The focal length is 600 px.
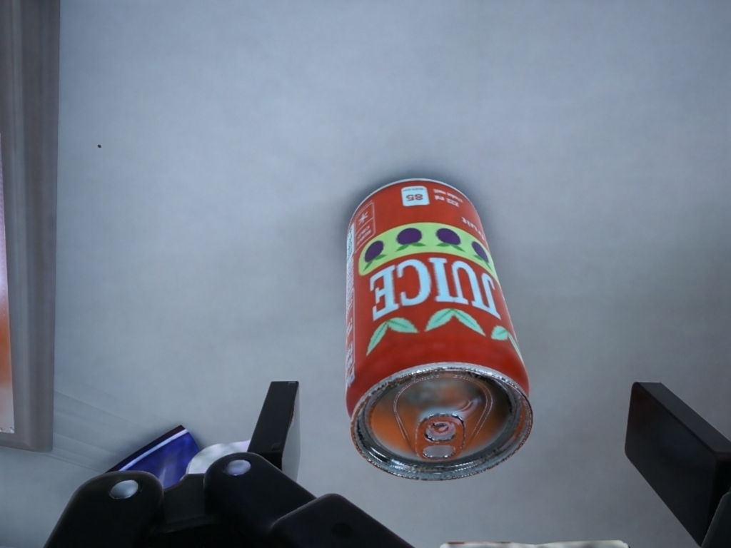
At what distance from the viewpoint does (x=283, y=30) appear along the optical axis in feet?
0.669

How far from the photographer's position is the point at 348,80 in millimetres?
215

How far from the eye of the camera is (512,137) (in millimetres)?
230

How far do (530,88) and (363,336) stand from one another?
0.112m

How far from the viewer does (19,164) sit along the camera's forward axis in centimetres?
23.1

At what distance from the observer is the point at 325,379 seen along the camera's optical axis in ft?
1.034

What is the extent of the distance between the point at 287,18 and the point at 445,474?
6.31 inches

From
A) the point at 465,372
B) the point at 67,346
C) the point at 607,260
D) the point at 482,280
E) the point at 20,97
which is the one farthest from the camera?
the point at 67,346

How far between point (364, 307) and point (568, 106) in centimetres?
11.1

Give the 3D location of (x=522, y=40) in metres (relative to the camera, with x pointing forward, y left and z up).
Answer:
(0.208, -0.055, 0.081)

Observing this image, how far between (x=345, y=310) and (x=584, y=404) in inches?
5.91

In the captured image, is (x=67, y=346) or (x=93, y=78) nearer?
(x=93, y=78)

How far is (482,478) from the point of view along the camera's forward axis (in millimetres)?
375

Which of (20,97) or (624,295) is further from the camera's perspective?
(624,295)

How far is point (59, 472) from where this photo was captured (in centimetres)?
36.3

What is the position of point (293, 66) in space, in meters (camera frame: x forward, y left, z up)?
(0.212, 0.026, 0.074)

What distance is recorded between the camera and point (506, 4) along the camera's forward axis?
200mm

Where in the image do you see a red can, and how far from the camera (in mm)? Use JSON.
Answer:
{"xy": [440, 402], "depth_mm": 170}
